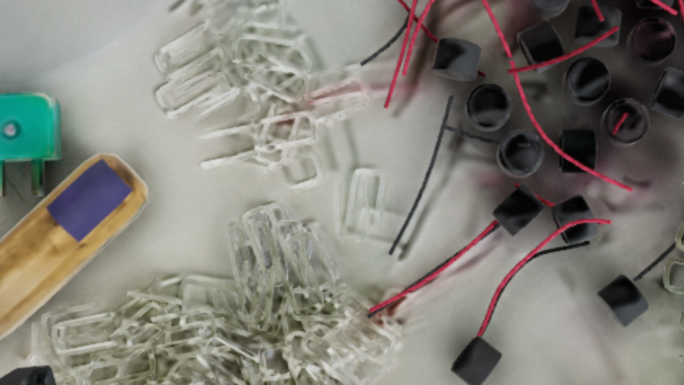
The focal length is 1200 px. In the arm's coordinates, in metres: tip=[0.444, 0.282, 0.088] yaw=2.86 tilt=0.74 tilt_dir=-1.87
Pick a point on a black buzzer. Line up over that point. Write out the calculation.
Black buzzer: pixel (617, 293)
Where the gripper would land: (427, 330)
Error right in the picture ~ 0.048 m
Error up in the picture ~ 0.010 m
Picture right, in the arm's axes = (cos(yaw), sin(yaw)) = (cos(2.86), sin(2.86)) = (-0.961, 0.278)
Picture up, in the arm's axes = (-sin(yaw), cos(yaw)) = (-0.278, -0.961)
Move = error right * picture right + error up * picture up = 0.048 * (-0.961, 0.278) + 0.010 * (-0.278, -0.961) = (-0.049, 0.004) m
New position = tip + move = (0.444, 0.282) + (-0.049, 0.004) = (0.395, 0.286) m
Length of the move = sqrt((-0.049)**2 + 0.004**2) = 0.049 m
Lined up before the move (within 0.02 m)? 0.049 >= 0.02, so no
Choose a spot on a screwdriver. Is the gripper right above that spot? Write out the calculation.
Screwdriver: pixel (0, 273)
Where the gripper would land: (427, 330)
Error right in the picture ~ -0.104 m
Error up in the picture ~ 0.015 m
Picture right, in the arm's axes = (cos(yaw), sin(yaw)) = (cos(2.86), sin(2.86)) = (-0.961, 0.278)
Picture up, in the arm's axes = (-sin(yaw), cos(yaw)) = (-0.278, -0.961)
Move = error right * picture right + error up * picture up = -0.104 * (-0.961, 0.278) + 0.015 * (-0.278, -0.961) = (0.096, -0.043) m
New position = tip + move = (0.444, 0.282) + (0.096, -0.043) = (0.540, 0.239) m
Length of the move = sqrt(0.096**2 + (-0.043)**2) = 0.105 m
Lined up (within 0.02 m)? 0.105 >= 0.02, so no
